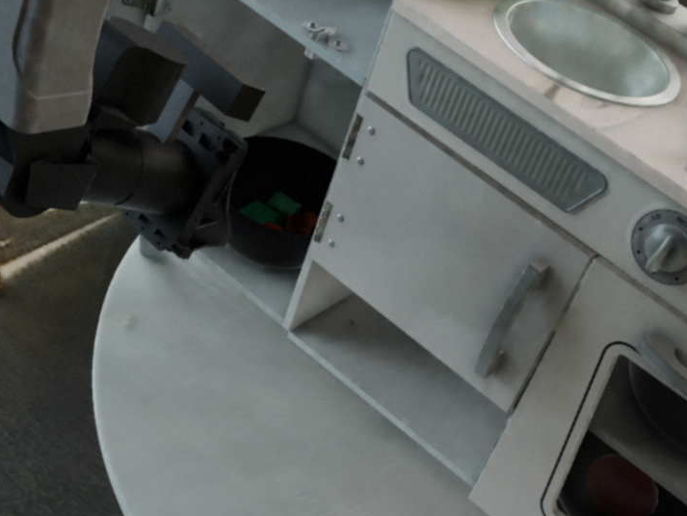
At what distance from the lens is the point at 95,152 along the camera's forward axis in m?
0.77

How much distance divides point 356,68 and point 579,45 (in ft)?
0.66

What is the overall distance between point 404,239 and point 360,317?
212 millimetres

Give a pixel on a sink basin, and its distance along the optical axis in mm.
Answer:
[574, 45], 1019 mm

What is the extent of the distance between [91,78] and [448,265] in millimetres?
376

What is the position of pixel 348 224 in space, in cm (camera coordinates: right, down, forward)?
(0.5, -3.0, 104.0)

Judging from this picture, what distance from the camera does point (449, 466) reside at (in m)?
1.08

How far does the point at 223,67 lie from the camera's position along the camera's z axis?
809 mm

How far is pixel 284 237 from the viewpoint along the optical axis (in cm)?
114.6

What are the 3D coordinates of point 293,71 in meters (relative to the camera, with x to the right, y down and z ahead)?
(-0.057, -0.215, 1.371)

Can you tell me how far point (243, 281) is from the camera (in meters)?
1.18

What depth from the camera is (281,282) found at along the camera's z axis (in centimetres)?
119.5

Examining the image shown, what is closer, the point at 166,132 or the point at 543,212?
the point at 166,132

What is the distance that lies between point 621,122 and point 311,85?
0.59 meters

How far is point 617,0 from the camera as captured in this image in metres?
1.02

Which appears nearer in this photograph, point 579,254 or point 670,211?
point 670,211

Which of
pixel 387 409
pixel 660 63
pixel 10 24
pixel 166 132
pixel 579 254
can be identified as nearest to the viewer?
pixel 10 24

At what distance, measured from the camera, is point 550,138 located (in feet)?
2.88
